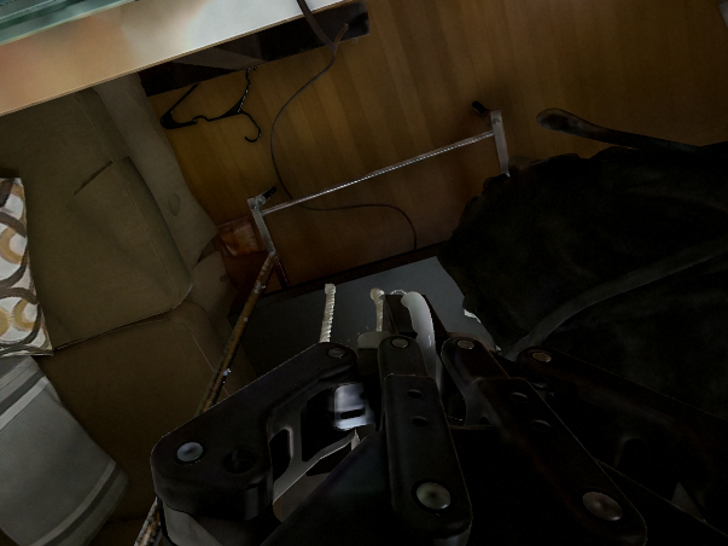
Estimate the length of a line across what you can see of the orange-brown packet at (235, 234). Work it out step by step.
Actual span: about 11.8 cm
Endpoints: (231, 221), (242, 254)
Span in the image = sqrt((242 - 231)^2 + (254 - 221)^2) = 35 px
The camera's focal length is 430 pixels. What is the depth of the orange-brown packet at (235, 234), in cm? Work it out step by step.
Depth = focal length * actual span / span in the image = 430 * 11.8 / 35 = 145.0 cm
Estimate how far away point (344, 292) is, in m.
1.006
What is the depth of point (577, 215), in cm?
56.4
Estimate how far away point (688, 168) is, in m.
0.442
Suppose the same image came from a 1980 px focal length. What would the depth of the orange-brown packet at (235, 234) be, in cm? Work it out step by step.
Depth = focal length * actual span / span in the image = 1980 * 11.8 / 35 = 667.5 cm
